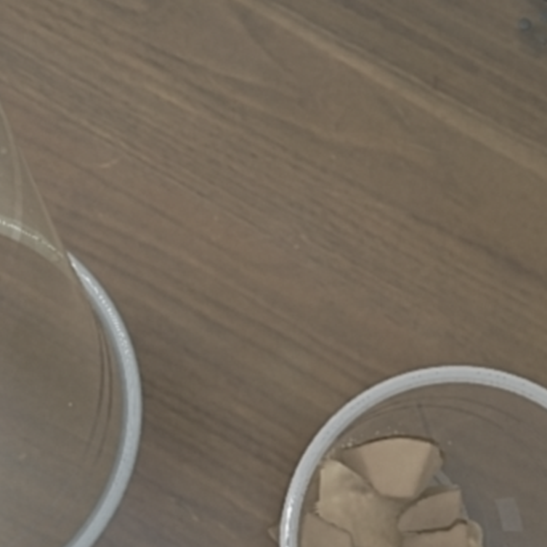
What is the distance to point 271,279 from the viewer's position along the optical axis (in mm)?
404

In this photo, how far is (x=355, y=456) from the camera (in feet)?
1.13

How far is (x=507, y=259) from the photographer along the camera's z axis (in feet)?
1.37

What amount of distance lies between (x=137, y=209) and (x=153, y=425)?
0.281ft

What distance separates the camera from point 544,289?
1.372ft

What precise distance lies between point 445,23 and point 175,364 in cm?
17.7

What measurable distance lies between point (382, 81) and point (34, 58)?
0.14m

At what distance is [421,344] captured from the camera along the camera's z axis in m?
0.41

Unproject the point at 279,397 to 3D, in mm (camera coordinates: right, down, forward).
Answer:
(2, 48, 394)

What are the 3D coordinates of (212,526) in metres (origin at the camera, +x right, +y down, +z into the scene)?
(-0.023, 0.096, 0.378)

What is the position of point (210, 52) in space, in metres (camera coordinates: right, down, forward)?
(-0.026, -0.088, 0.422)

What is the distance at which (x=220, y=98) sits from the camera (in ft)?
1.37

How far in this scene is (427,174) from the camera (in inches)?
16.64

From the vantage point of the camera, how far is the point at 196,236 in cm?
40.4

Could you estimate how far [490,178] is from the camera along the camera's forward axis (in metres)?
0.43
